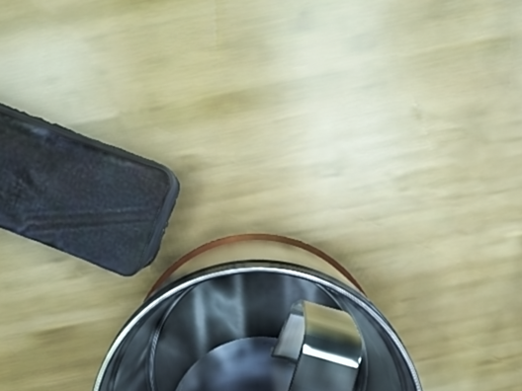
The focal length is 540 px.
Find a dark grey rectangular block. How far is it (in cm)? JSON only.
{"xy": [2, 151], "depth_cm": 22.6}
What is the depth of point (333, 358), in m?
0.126
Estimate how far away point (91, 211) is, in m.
0.228
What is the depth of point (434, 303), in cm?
26.4
